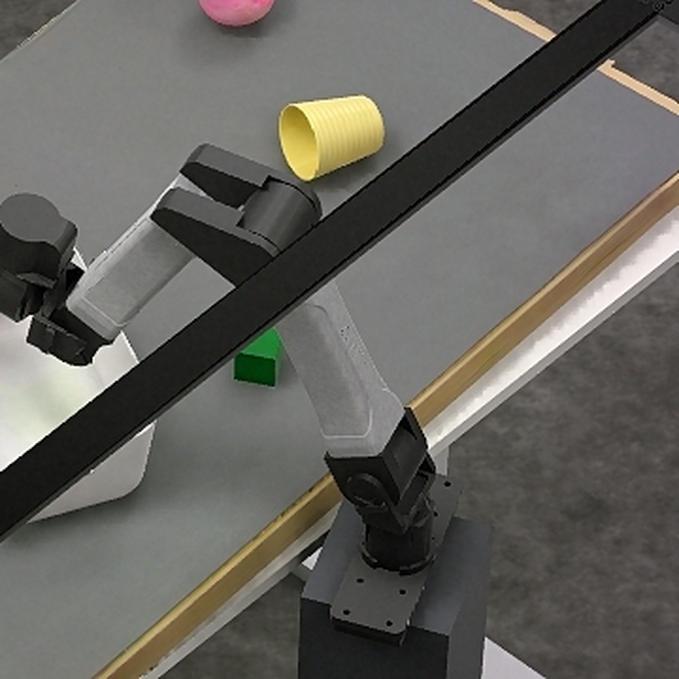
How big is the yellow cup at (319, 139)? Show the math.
Real span ≈ 10.5 cm
Edges: (281, 144), (384, 131)
Span in the image = √((384 - 281)² + (144 - 131)²) = 104 px
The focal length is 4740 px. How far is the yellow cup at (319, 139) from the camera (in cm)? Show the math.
Distance from the camera = focal length × real span / span in the image = 4740 × 10.5 / 104 = 478.6 cm
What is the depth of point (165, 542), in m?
4.329
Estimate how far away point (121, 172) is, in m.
4.672
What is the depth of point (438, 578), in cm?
429.8
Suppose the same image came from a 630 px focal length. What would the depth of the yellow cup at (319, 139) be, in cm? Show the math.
Distance from the camera = focal length × real span / span in the image = 630 × 10.5 / 104 = 63.6 cm
